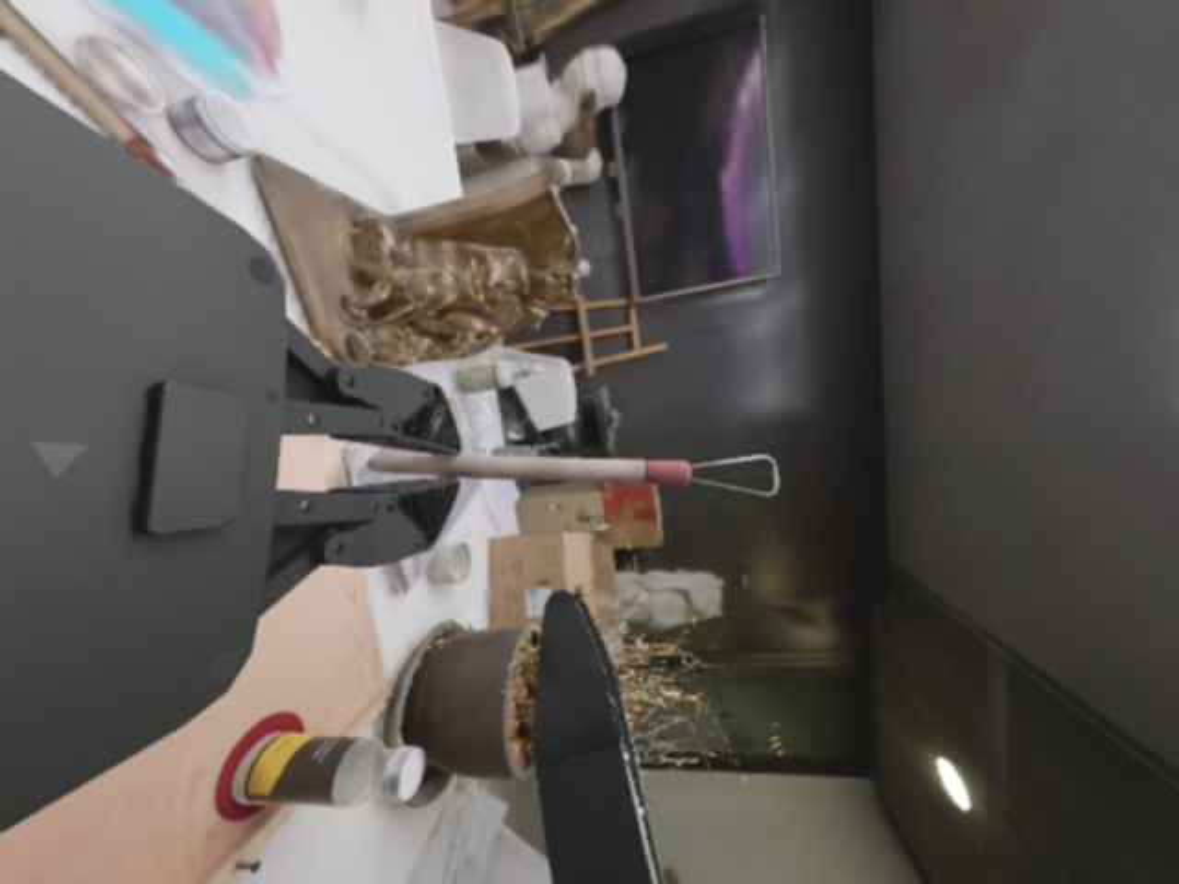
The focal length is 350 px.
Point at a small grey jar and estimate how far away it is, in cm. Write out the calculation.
Pixel: (231, 133)
Opposite edges: (182, 143), (244, 112)
Apparent size = √((244 − 182)² + (143 − 112)²) = 69 px
Real size ≈ 7.6 cm
Depth = focal length × real size / apparent size = 350 × 7.6 / 69 = 38.6 cm
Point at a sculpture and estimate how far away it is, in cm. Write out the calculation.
Pixel: (481, 280)
Opposite edges: (282, 258), (578, 265)
Apparent size = √((578 − 282)² + (265 − 258)²) = 296 px
Real size ≈ 56.7 cm
Depth = focal length × real size / apparent size = 350 × 56.7 / 296 = 67.0 cm
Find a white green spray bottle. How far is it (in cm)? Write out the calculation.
Pixel: (476, 382)
Opposite edges: (451, 382), (543, 367)
Apparent size = √((543 − 451)² + (382 − 367)²) = 93 px
Real size ≈ 23.8 cm
Depth = focal length × real size / apparent size = 350 × 23.8 / 93 = 89.6 cm
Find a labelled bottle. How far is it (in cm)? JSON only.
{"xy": [268, 774], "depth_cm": 36.1}
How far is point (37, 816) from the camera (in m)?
0.257
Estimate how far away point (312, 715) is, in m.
0.455
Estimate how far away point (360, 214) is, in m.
0.611
